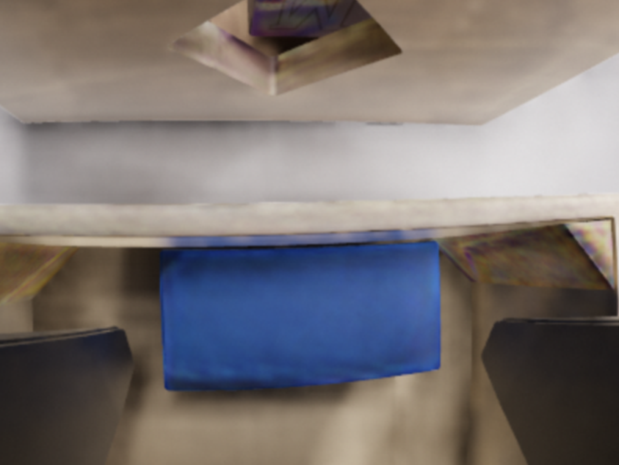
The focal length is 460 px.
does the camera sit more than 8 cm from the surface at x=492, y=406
yep
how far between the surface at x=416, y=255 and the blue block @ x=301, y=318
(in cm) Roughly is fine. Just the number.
3
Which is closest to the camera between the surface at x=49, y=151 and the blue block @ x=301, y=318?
blue block @ x=301, y=318
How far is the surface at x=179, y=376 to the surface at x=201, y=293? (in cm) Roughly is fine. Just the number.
2
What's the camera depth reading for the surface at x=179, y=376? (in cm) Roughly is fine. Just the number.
9
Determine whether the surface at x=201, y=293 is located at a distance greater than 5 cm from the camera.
yep
